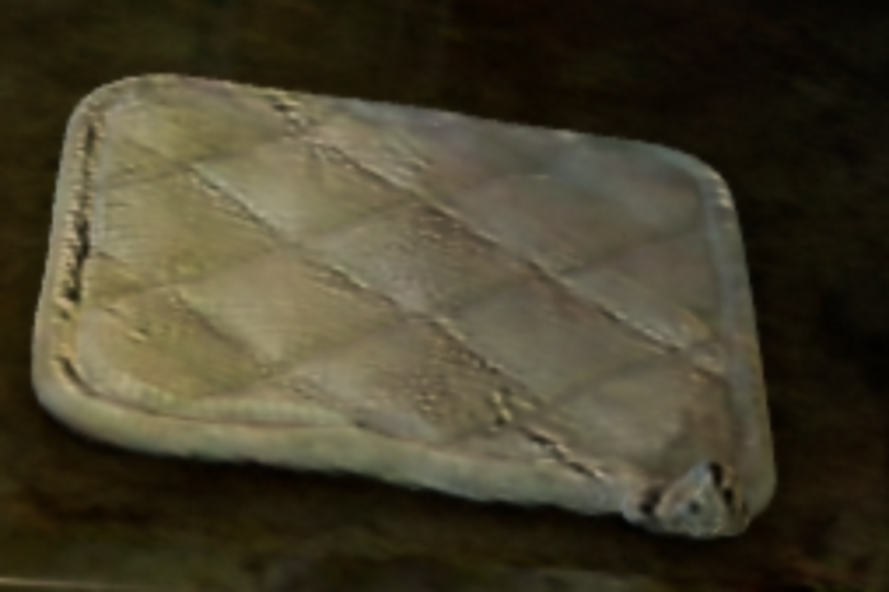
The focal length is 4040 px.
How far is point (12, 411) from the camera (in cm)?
104.6
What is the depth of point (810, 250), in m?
1.200
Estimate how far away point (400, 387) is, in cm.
105.9
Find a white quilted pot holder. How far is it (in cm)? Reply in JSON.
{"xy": [243, 338], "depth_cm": 107.8}
